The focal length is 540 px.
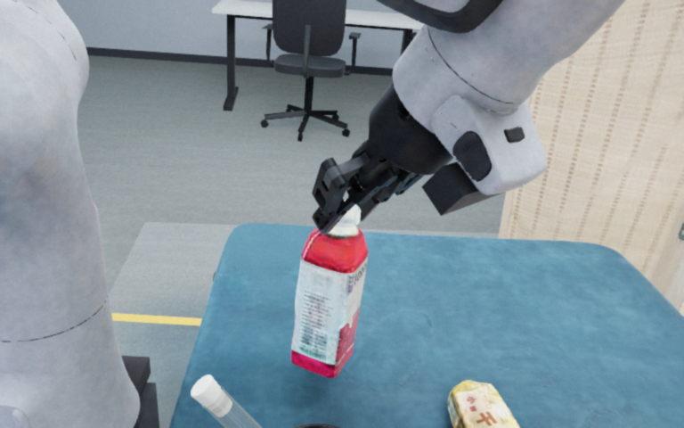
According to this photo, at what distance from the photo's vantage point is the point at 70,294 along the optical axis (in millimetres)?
427

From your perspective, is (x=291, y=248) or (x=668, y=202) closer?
(x=291, y=248)

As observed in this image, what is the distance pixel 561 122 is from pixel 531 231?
28.0 cm

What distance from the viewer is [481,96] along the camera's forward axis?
0.348 metres

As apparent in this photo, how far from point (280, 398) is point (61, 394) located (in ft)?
0.751

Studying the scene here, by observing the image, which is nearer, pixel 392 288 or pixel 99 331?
pixel 99 331

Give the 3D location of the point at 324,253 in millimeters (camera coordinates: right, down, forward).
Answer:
(-17, 38, 516)

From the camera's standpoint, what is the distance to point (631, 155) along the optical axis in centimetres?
103.7

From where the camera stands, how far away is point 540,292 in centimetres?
84.0

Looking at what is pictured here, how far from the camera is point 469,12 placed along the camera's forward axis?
30.1cm

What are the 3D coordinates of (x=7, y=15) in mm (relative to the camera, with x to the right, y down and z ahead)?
(-202, -119, 326)

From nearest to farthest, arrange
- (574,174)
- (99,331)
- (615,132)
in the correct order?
(99,331)
(615,132)
(574,174)

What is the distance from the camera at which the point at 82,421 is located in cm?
47.2

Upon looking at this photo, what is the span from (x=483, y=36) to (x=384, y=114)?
0.334 ft

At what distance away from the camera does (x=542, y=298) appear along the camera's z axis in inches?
32.47

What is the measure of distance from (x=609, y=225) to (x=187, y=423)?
90.9cm

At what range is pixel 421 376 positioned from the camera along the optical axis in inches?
25.51
